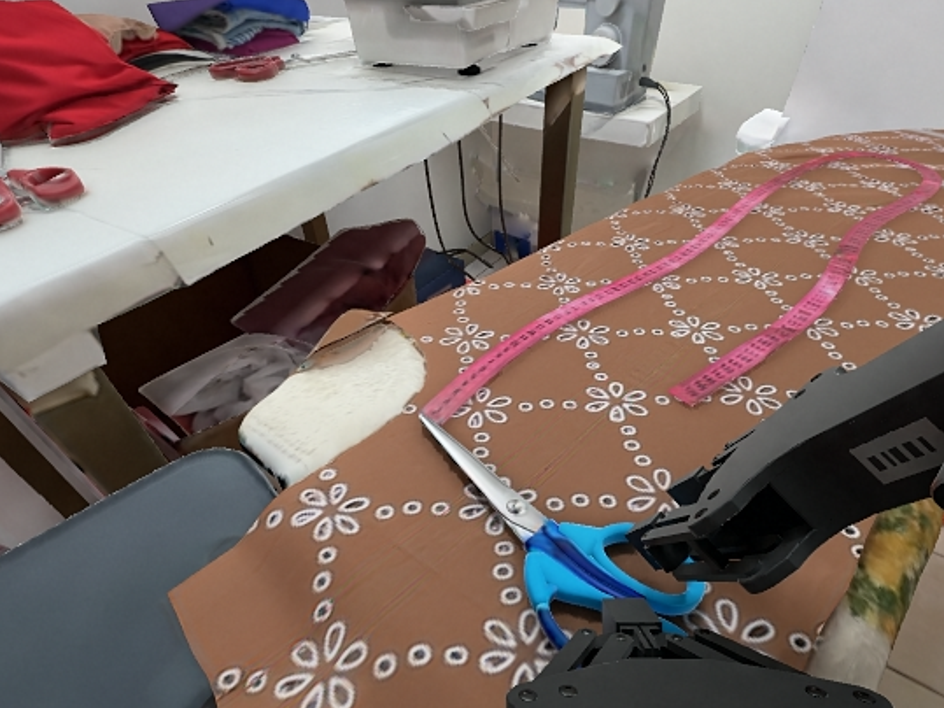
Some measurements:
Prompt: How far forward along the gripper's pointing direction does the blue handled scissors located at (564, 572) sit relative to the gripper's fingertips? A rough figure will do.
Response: about 2 cm

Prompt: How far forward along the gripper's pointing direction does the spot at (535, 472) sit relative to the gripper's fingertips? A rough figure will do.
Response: about 7 cm

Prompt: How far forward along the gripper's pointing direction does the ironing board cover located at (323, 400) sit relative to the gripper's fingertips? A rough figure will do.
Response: about 11 cm

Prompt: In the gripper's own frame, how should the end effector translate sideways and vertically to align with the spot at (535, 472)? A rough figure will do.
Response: left: 2 cm; up: 4 cm

